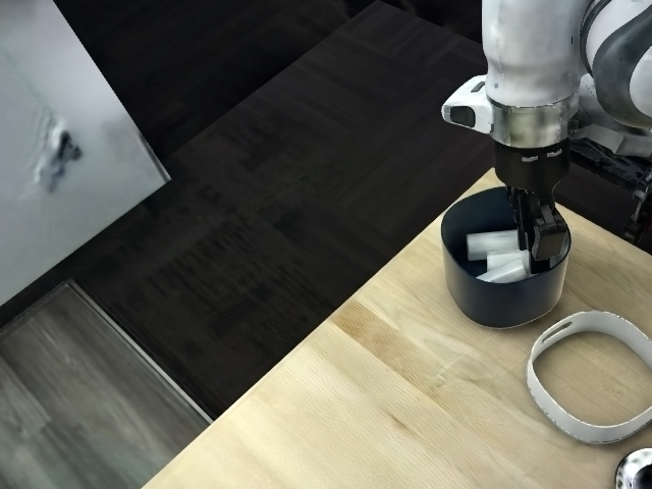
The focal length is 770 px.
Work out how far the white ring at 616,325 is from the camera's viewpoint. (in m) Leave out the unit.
0.85
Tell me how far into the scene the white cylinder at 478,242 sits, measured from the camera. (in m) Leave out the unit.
0.93
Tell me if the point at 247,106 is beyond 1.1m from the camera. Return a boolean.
True
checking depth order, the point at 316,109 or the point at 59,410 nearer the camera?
point at 59,410
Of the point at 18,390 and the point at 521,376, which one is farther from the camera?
point at 18,390
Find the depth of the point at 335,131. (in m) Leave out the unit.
2.40
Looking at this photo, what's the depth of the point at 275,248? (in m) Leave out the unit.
2.14
